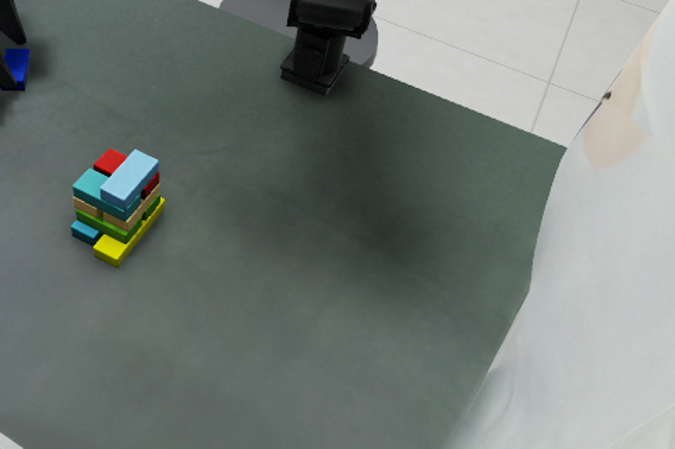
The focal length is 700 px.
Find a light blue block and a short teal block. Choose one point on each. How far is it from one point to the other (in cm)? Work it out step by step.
Light blue block: pixel (127, 184), depth: about 60.2 cm
Short teal block: pixel (92, 188), depth: about 61.6 cm
Gap in the image plane: about 3.3 cm
Depth gap = 61.6 - 60.2 = 1.4 cm
Distance = sqrt(gap in the image plane^2 + depth gap^2) = sqrt(3.3^2 + 1.4^2) = 3.6 cm
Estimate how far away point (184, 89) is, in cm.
80.3
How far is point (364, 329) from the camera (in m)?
0.628
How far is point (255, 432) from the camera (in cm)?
55.9
